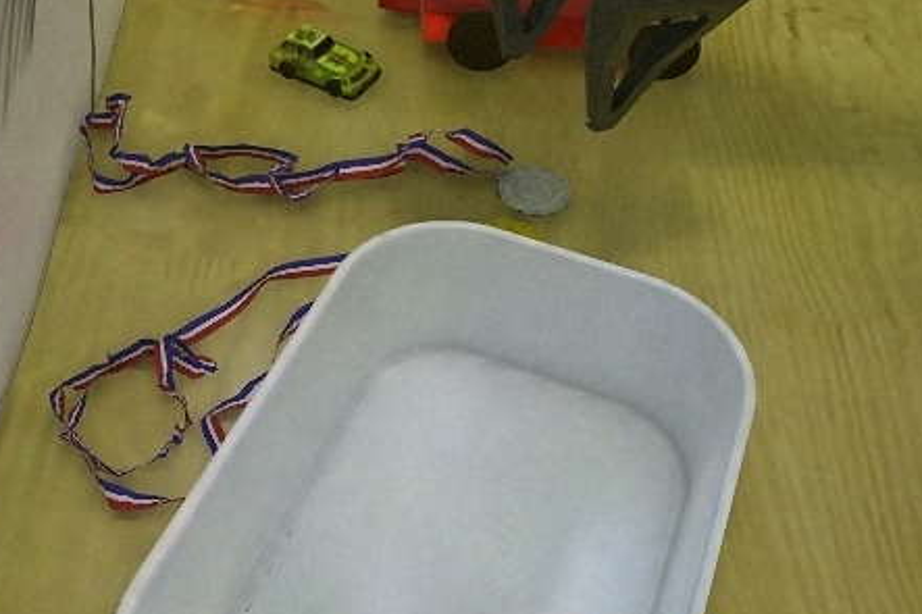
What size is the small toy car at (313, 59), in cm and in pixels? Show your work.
True span ≈ 5.6 cm
Edge pixels: (278, 42), (370, 86)
Span in the image = √((370 − 278)² + (86 − 42)²) = 102 px
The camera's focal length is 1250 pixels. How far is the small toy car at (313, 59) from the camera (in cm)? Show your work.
Depth = focal length × true span ÷ span in the image = 1250 × 5.6 ÷ 102 = 68.6 cm
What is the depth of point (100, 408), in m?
0.512
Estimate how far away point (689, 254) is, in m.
0.592
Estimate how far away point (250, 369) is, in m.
0.530
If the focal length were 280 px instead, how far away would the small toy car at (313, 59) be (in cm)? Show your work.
Depth = focal length × true span ÷ span in the image = 280 × 5.6 ÷ 102 = 15.4 cm
